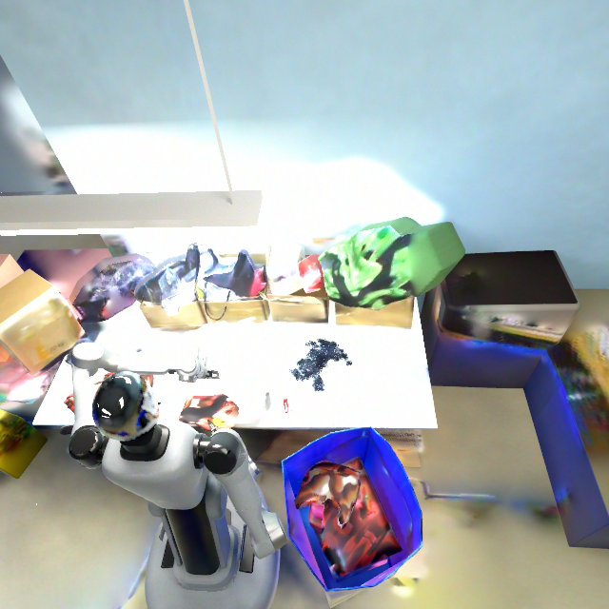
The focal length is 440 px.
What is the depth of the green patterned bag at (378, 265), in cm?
212.0
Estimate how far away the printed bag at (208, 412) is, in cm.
195.7
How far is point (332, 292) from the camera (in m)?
2.093
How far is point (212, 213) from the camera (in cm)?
131.9
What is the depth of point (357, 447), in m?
1.993
